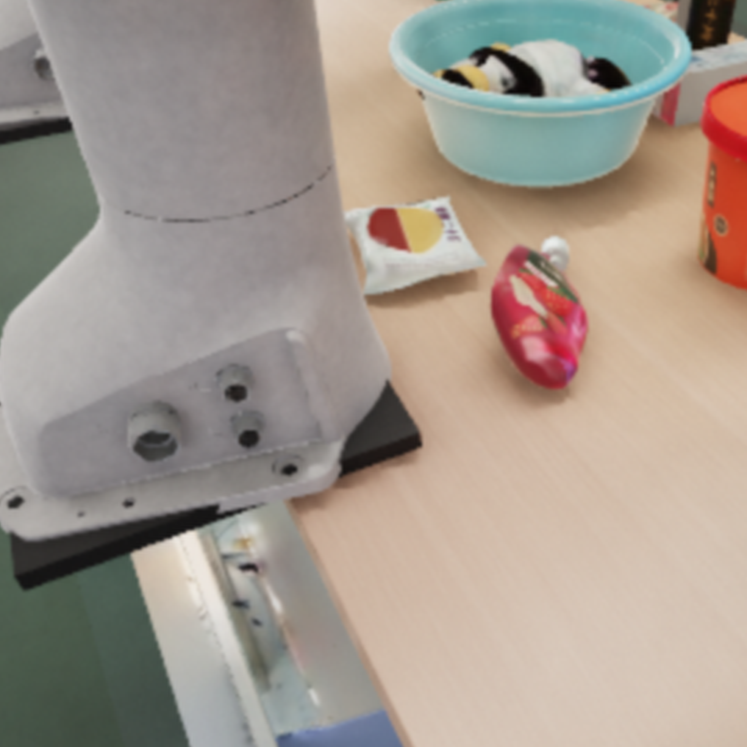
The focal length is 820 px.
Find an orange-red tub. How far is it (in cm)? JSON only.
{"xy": [742, 242], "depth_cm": 53.5}
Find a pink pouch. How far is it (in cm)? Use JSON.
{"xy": [559, 326], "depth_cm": 48.0}
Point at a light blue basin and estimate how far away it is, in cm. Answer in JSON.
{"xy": [526, 145], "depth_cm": 61.7}
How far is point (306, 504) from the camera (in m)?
0.423
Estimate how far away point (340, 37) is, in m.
0.910
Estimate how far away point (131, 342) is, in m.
0.368
